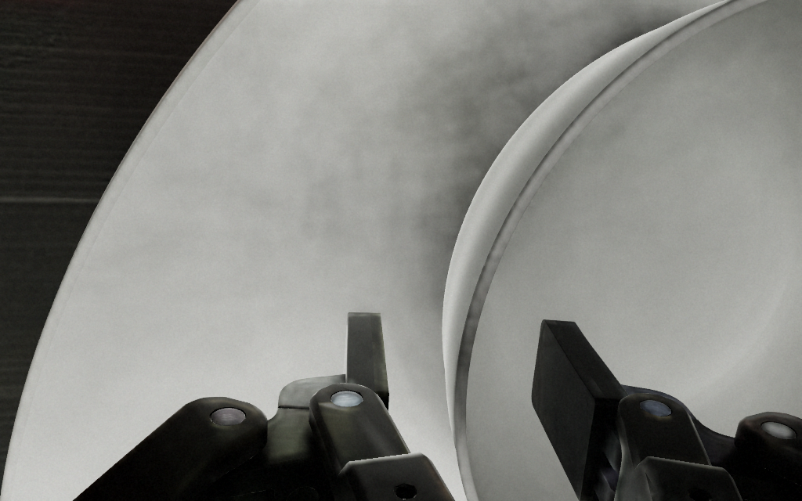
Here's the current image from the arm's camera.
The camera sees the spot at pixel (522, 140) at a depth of 0.17 metres.
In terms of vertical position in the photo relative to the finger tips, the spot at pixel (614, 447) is further down.
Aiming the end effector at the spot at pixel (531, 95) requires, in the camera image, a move up.
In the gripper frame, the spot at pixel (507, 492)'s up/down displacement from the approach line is 0.05 metres down.
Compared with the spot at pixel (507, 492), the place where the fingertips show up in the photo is higher.
